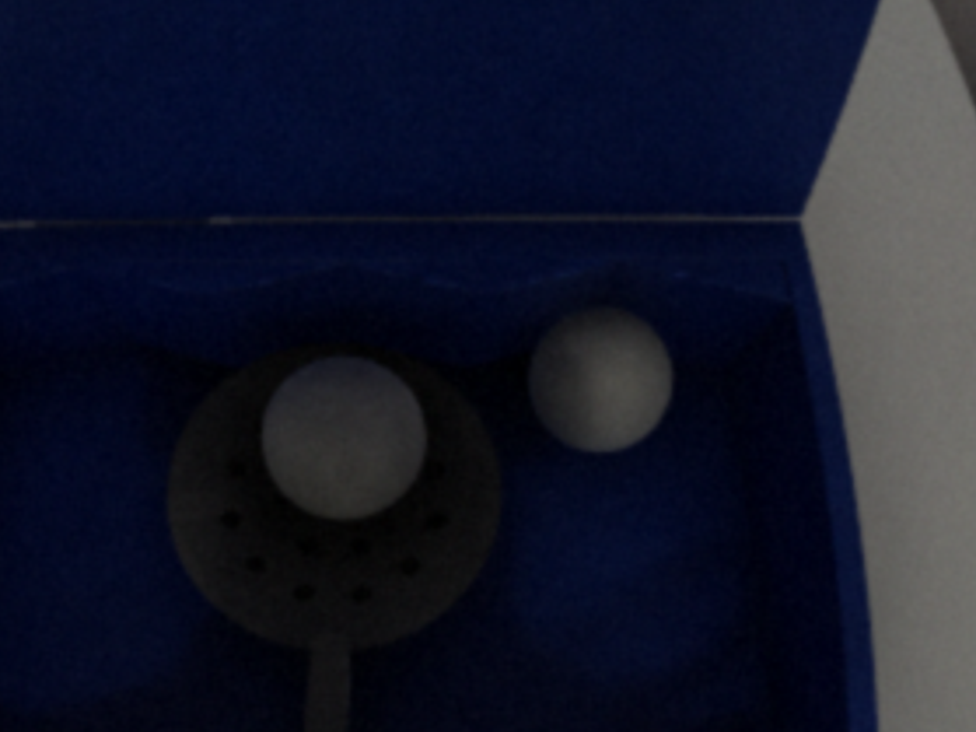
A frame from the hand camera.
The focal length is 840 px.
the pale grey ball located at [596, 355] physical width (m)	0.026
depth to the pale grey ball located at [596, 355] (m)	0.145
